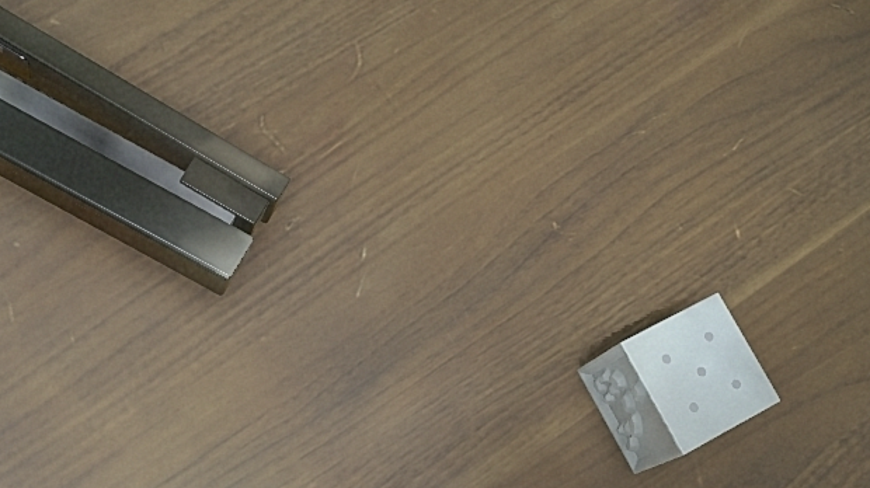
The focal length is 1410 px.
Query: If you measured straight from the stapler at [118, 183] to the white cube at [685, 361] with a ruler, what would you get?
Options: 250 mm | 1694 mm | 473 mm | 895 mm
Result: 250 mm
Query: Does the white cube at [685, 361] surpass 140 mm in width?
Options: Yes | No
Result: No
